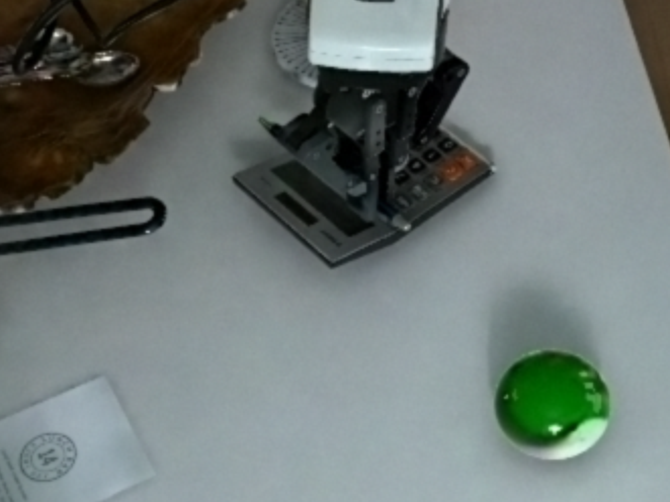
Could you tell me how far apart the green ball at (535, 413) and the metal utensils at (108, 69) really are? 420 mm
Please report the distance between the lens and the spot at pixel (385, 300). 933 mm
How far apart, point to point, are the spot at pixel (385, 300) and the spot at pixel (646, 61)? 1238 mm
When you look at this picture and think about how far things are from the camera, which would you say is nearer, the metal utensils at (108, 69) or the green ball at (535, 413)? the green ball
